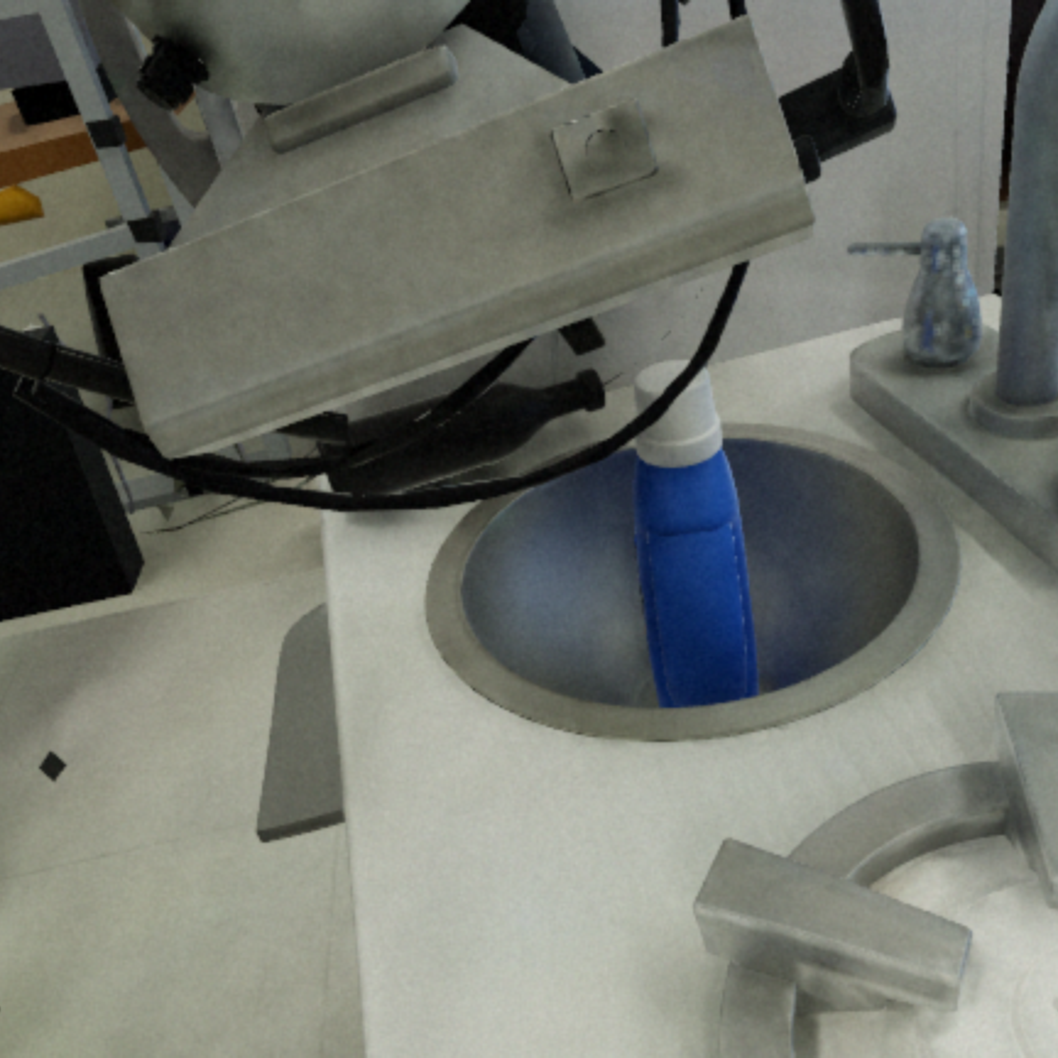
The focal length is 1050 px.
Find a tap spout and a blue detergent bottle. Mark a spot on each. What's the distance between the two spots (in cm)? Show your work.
Tap spout: pixel (1029, 322), depth ≈ 31.7 cm
Blue detergent bottle: pixel (679, 628), depth ≈ 29.7 cm
Gap across the image ≈ 14.0 cm
Depth gap = 31.7 − 29.7 = 2.0 cm
Distance = √(gap across the image² + depth gap²) = √(14.0² + 2.0²) = 14.1 cm
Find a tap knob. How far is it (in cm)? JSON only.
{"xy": [939, 304], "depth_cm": 36.2}
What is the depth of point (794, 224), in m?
0.184
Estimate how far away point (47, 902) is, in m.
1.402
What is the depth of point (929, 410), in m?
0.353
